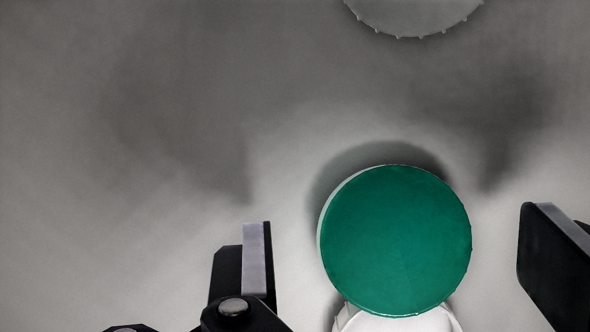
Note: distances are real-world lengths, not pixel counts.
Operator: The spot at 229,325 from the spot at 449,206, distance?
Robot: 3.4 in or so.
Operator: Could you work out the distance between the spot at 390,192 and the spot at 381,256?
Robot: It comes to 0.7 in.
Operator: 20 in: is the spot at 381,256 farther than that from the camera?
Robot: nope
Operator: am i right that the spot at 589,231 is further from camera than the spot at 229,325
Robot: yep
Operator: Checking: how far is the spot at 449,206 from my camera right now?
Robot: The camera is 7.0 in from the spot at 449,206.
